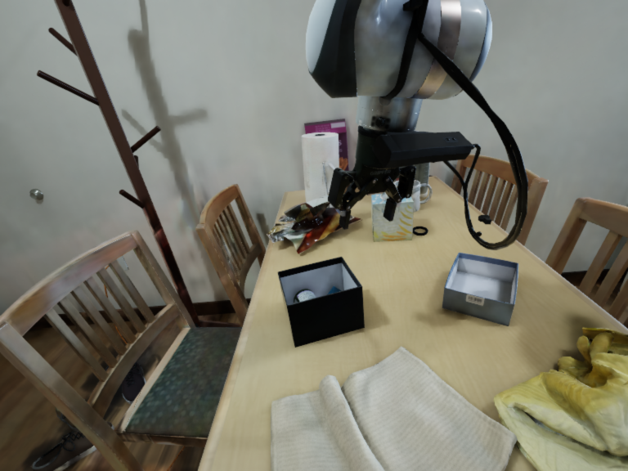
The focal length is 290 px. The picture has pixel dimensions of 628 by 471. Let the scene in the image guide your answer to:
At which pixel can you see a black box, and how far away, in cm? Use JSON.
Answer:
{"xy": [316, 324], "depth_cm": 58.3}

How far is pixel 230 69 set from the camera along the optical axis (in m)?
1.27

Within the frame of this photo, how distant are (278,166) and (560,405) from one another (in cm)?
130.5

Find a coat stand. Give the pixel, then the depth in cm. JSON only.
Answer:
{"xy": [96, 81], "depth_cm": 100.2}

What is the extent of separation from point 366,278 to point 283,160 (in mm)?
875

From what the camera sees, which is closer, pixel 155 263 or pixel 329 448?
pixel 329 448

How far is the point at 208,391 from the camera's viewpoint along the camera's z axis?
33.70 inches

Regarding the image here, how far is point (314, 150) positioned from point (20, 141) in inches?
57.54

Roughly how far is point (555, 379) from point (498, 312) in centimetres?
15.4

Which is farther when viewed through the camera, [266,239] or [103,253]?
[266,239]

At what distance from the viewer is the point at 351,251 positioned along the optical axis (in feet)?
2.96

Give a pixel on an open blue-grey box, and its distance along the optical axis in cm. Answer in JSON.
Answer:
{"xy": [488, 301], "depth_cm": 57.7}

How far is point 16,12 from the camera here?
118.7cm

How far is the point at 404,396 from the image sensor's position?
0.47 metres

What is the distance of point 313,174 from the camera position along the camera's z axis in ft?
3.73

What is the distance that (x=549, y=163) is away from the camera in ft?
4.69

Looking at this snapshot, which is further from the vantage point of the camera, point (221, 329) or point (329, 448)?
point (221, 329)

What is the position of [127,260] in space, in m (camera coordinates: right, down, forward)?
(-1.097, 0.146, 1.729)

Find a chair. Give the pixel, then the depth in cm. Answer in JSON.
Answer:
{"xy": [561, 256], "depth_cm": 89.5}

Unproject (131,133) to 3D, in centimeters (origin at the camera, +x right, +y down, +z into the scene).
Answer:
(-86.7, -48.3, 139.7)

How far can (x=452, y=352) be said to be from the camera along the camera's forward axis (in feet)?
1.78
